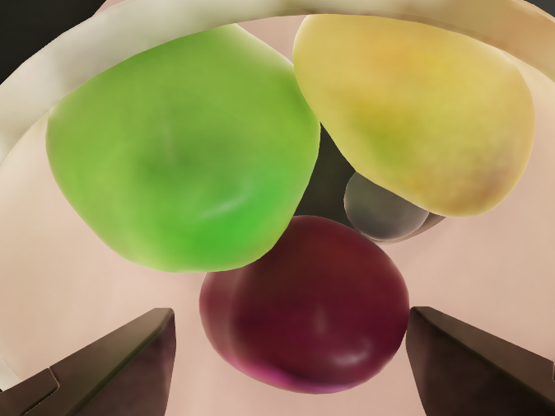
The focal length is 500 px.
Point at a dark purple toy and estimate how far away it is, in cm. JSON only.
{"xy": [273, 308], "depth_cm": 9.4}
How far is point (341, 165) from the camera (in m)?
0.109
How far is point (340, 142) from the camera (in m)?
0.077
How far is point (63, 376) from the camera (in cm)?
7.1
